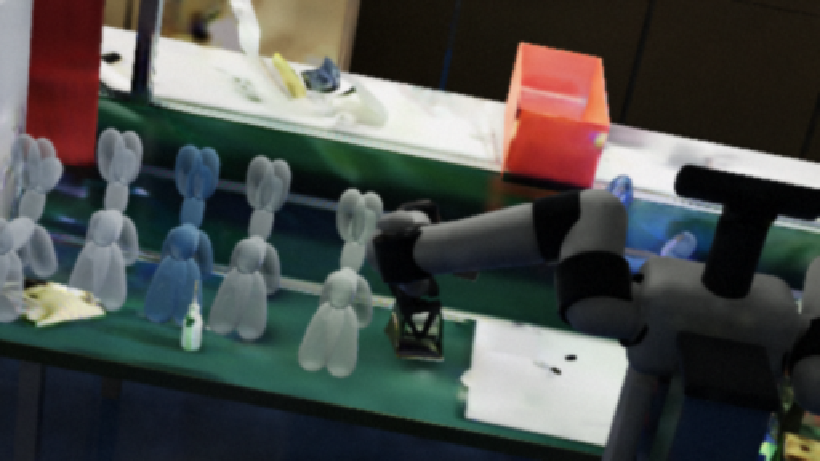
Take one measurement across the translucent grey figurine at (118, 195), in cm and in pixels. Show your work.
Physical span ≈ 29.0 cm
Edges: (96, 302), (132, 131)
Span in pixels = √((132 − 96)² + (302 − 131)²) = 175 px
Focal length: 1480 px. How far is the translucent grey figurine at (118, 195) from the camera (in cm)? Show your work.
Distance = focal length × physical span ÷ span in pixels = 1480 × 29.0 ÷ 175 = 245.3 cm
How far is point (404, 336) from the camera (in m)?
2.433
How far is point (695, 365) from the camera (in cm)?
170.5
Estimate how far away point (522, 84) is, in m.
3.561
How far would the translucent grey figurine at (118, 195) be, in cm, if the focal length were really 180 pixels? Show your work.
Distance = focal length × physical span ÷ span in pixels = 180 × 29.0 ÷ 175 = 29.8 cm
